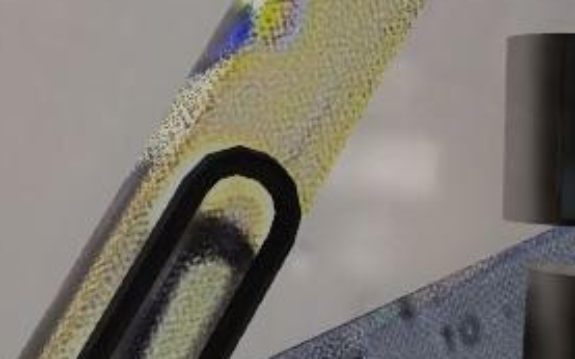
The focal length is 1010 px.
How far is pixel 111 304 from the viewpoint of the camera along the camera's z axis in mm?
104

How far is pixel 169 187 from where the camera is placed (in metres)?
0.108

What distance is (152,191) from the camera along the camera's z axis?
108mm

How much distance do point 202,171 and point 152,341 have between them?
0.063 feet

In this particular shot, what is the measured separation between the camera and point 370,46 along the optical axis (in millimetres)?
116

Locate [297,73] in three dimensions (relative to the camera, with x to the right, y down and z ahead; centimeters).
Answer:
(0.1, -1.2, 11.2)

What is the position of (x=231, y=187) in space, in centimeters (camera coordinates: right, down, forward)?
(-0.6, 0.1, 11.1)

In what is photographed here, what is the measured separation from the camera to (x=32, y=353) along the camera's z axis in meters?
0.109

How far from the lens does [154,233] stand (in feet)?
0.344

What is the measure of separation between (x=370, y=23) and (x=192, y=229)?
3.1 cm

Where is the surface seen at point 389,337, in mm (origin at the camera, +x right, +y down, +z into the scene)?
(14, 21, 137)

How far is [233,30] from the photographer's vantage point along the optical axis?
112mm

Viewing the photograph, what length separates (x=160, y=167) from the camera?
10.8 centimetres

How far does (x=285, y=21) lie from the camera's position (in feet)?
0.363
